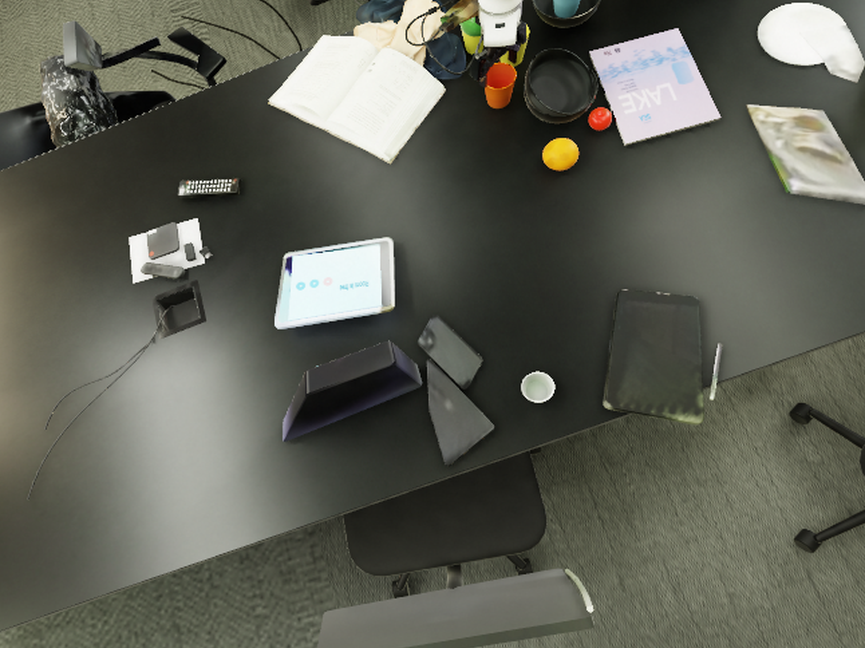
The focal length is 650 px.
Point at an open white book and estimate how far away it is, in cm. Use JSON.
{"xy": [384, 107], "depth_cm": 160.4}
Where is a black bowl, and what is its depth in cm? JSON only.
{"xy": [563, 82], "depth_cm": 156.2}
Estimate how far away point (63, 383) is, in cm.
157.4
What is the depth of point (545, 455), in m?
2.013
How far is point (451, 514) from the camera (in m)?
1.554
